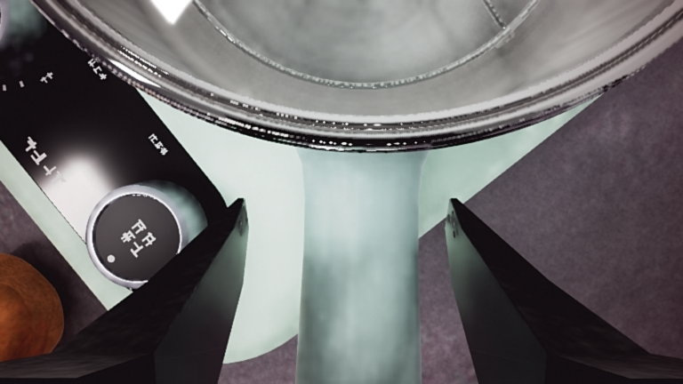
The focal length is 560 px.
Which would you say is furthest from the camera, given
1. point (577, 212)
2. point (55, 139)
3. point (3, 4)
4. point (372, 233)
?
point (577, 212)

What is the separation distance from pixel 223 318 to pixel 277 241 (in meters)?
0.064

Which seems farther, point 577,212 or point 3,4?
point 577,212

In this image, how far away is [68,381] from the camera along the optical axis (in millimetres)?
69

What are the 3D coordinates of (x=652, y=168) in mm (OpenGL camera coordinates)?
(135, 10, -241)

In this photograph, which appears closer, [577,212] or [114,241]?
[114,241]

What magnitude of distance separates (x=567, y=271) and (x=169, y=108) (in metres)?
0.179

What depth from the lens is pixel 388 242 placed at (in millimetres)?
121

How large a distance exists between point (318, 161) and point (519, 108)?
0.149ft

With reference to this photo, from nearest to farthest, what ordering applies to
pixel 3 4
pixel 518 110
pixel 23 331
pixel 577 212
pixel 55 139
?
pixel 518 110, pixel 3 4, pixel 55 139, pixel 23 331, pixel 577 212

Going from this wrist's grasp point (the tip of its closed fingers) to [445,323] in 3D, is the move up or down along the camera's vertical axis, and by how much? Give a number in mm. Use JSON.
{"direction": "down", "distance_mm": 51}

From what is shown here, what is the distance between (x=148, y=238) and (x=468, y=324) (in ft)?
0.321

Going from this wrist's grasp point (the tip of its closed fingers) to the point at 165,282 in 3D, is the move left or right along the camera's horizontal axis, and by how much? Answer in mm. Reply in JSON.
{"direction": "left", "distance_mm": 36}

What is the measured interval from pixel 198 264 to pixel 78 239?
9.6 cm

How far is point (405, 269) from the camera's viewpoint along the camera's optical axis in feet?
0.409

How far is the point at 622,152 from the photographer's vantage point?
0.789 feet

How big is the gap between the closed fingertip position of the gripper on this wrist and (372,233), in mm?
25

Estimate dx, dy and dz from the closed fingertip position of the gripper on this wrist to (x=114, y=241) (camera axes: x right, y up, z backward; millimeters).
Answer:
(-70, -8, -24)

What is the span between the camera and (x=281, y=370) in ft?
0.814

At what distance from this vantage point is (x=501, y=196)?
242 mm

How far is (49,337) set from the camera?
0.226 metres

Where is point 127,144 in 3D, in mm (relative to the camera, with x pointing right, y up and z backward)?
(-72, 16, -186)

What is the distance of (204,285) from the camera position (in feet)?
0.363

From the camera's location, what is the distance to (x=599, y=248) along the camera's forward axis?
0.243 meters

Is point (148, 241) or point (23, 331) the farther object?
point (23, 331)

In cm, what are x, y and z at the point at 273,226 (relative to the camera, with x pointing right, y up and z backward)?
(-2.3, -1.2, -18.7)

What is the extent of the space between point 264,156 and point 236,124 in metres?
0.092
